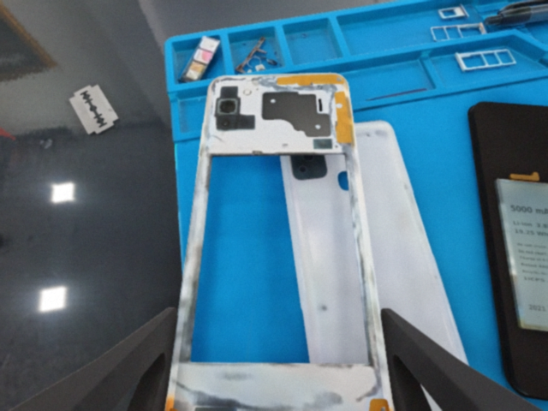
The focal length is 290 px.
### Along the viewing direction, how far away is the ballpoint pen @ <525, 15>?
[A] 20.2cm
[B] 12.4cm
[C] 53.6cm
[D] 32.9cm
A

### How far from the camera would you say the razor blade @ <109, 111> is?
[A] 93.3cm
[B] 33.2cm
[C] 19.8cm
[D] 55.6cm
C

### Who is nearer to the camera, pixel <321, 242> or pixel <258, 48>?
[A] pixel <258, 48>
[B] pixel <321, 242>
B

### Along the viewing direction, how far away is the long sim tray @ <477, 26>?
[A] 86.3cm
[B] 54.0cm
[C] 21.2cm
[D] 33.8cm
C

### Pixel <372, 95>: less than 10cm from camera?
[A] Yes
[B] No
B

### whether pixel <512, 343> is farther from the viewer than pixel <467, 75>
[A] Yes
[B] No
B

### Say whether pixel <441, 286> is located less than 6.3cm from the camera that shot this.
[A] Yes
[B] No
B

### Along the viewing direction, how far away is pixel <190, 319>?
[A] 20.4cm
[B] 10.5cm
B

